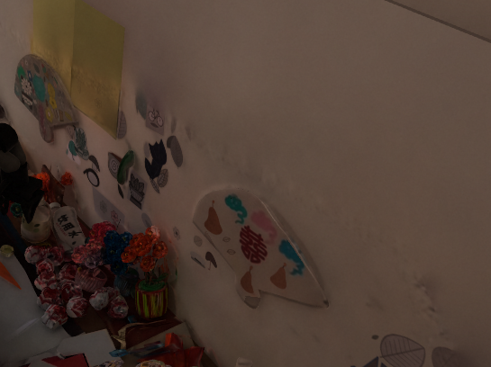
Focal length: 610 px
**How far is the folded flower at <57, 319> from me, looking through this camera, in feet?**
4.2 ft

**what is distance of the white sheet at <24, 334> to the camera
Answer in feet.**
4.2 ft

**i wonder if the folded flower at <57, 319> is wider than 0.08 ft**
yes

